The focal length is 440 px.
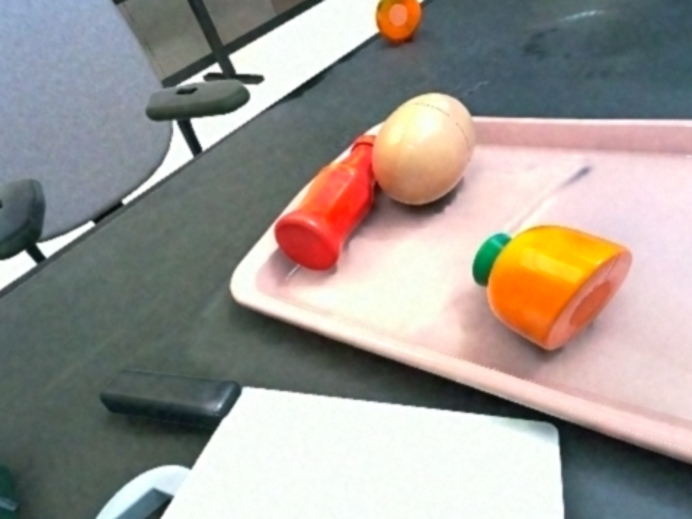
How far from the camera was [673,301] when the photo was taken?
13.2 cm

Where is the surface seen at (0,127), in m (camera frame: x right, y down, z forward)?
(-0.542, -0.209, 0.736)

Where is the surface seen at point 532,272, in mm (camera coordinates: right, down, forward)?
(51, 4, 115)

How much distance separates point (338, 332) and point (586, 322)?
7.9 centimetres

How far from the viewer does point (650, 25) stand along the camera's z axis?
0.28 meters

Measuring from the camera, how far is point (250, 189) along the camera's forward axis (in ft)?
0.90

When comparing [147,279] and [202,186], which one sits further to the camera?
[202,186]

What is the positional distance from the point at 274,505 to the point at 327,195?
0.384ft

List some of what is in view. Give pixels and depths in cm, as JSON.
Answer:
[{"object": "red plastic toy", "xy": [313, 250], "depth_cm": 18.3}, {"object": "toy cleaver", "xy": [234, 511], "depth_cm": 11.8}, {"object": "brown egg", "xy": [438, 150], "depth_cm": 17.6}, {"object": "orange toy", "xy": [396, 26], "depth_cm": 37.7}, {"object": "grey wrench", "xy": [127, 500], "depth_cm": 13.4}]

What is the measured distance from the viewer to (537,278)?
0.11 meters

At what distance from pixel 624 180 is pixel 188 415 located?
0.629 feet

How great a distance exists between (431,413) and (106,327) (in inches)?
6.44

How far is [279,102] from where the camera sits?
370mm

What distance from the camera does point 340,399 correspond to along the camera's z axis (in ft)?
0.47

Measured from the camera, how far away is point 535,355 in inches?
5.28

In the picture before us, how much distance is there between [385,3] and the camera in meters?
0.37

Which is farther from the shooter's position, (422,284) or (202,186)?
(202,186)
